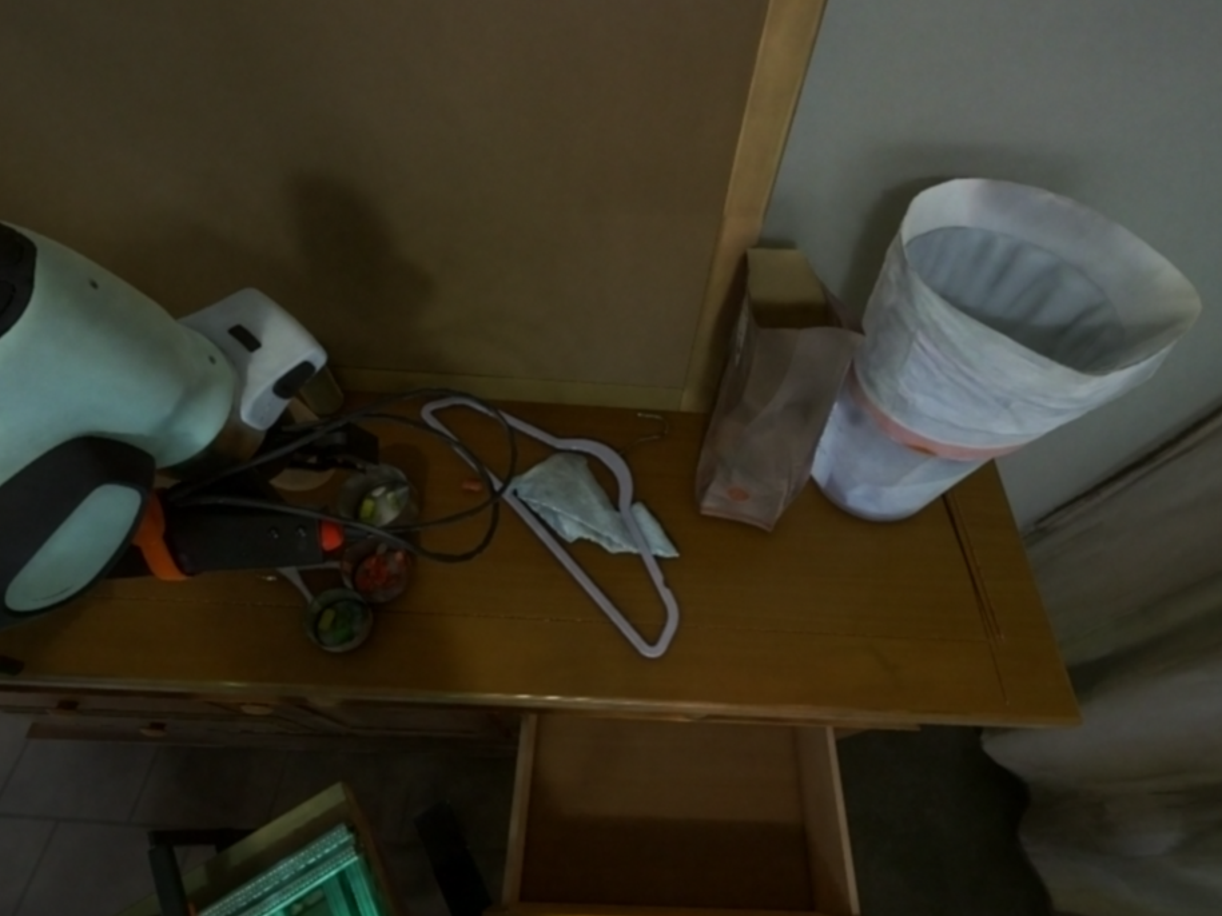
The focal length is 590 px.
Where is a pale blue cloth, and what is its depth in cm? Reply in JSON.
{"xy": [586, 501], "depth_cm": 69.9}
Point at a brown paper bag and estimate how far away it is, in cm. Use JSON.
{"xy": [749, 477], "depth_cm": 65.2}
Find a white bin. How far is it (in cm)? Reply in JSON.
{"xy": [1037, 271], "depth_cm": 58.7}
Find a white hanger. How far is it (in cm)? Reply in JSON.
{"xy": [615, 464], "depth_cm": 74.6}
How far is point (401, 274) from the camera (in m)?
0.64
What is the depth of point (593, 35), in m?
0.45
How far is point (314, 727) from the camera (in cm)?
119.8
